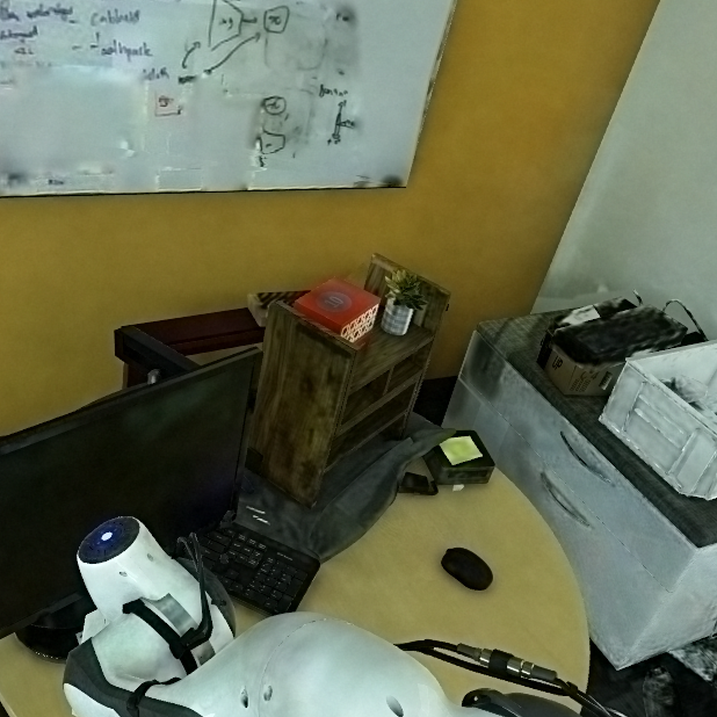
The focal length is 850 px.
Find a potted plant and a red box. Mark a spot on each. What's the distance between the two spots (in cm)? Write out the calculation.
Potted plant: pixel (400, 302), depth ≈ 153.0 cm
Red box: pixel (326, 308), depth ≈ 141.3 cm
Offset in the image plane ≈ 14.2 cm
Depth offset = 153.0 - 141.3 = 11.7 cm
Distance = sqrt(offset in the image plane^2 + depth offset^2) = sqrt(14.2^2 + 11.7^2) = 18.4 cm
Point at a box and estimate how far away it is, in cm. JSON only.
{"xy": [595, 347], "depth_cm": 220.3}
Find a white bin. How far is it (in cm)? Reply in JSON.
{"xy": [696, 431], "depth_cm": 198.3}
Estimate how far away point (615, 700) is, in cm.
227.1
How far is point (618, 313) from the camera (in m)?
2.360
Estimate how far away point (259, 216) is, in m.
2.346
